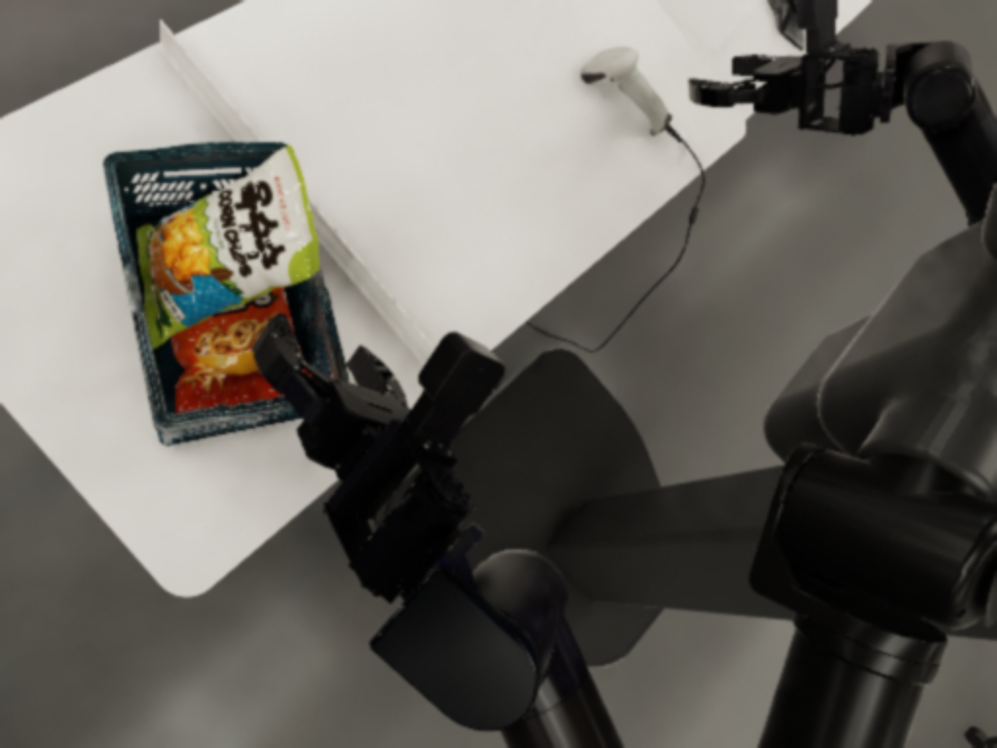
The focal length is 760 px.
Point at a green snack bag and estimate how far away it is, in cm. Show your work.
Position in the image: (261, 242)
Opposite edges: (200, 199), (246, 301)
Size in the image = sqrt((246 - 200)^2 + (301 - 199)^2) = 112 px
True size ≈ 12.7 cm
Depth = focal length * true size / size in the image = 760 * 12.7 / 112 = 86.2 cm
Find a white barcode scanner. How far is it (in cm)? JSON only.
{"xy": [606, 65], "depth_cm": 120.4}
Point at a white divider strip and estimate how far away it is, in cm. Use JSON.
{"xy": [382, 295], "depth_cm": 101.5}
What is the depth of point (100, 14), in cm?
174.1
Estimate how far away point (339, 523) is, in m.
0.581
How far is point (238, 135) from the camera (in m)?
1.019
